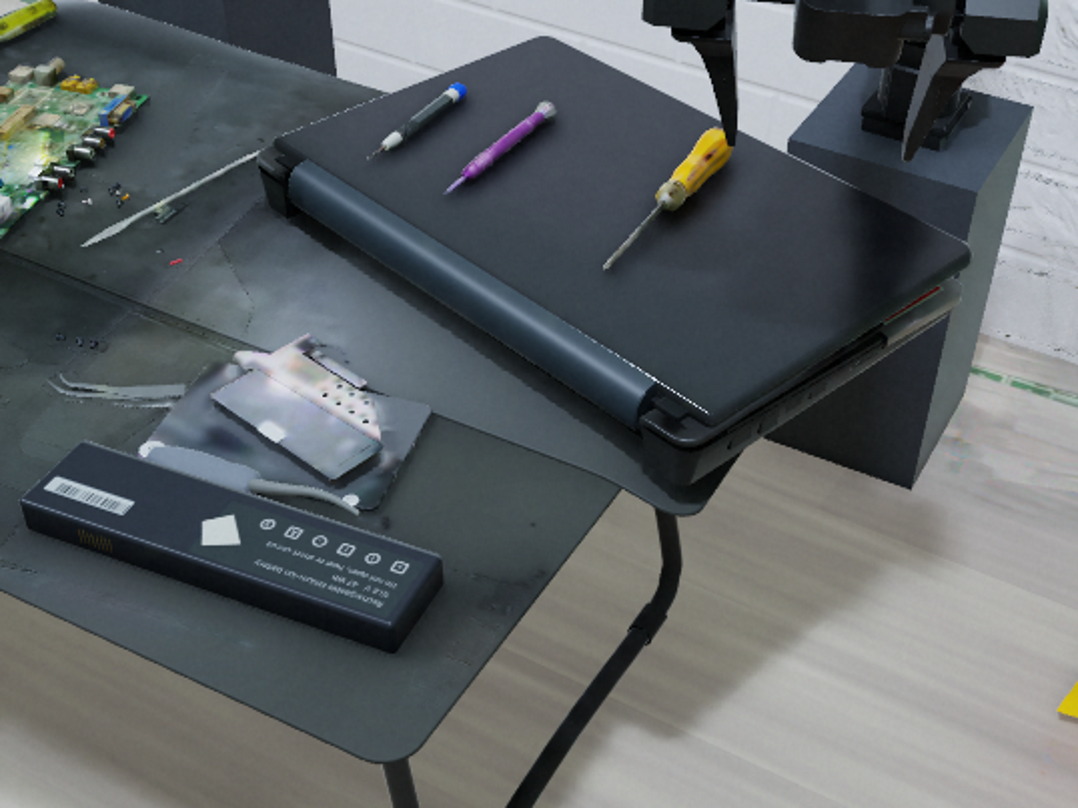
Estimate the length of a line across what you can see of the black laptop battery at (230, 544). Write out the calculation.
Actual size ≈ 5.4 cm
Edges: (215, 593), (248, 493)
Size in the image = sqrt((248 - 215)^2 + (593 - 493)^2) = 105 px
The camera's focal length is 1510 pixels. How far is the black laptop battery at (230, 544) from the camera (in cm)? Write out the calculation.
Distance = focal length * actual size / size in the image = 1510 * 5.4 / 105 = 77.7 cm
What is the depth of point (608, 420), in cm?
82.7
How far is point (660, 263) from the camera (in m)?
0.858
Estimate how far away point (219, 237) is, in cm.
94.1
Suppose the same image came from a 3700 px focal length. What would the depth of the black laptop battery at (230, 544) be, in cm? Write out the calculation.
Distance = focal length * actual size / size in the image = 3700 * 5.4 / 105 = 190.3 cm
